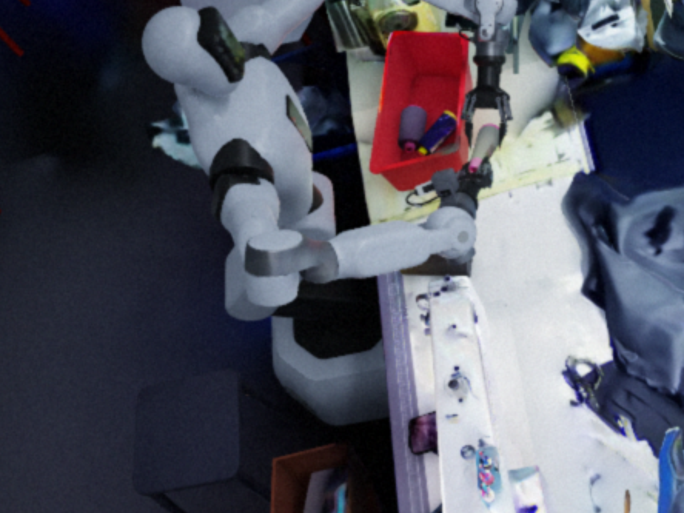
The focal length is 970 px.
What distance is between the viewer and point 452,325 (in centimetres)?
192.3

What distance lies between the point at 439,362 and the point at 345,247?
1.185ft

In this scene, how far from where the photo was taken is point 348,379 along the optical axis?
273.3 cm

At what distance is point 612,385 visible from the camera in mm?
1967

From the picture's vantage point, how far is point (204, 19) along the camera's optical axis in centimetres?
182.0

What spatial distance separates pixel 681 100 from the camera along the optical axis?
2268 millimetres

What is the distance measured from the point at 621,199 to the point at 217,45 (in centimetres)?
93.2

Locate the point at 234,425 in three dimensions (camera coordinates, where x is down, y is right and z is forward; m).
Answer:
(0.455, -0.288, 2.585)

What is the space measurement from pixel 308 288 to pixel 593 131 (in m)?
0.86

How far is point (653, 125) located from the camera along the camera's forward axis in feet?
7.42

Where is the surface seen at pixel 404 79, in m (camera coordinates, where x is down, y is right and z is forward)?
(-0.459, 0.161, 2.505)

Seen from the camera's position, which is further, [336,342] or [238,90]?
[336,342]

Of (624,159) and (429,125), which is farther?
(429,125)

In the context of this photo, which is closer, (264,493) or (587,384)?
(587,384)

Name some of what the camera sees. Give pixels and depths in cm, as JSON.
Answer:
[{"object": "dark grey fabric", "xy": [644, 399], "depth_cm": 193.3}, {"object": "long white box", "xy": [490, 372], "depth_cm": 187.7}]

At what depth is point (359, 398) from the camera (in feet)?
9.08

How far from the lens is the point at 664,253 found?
2.03 metres

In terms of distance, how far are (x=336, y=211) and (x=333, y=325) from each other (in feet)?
1.19
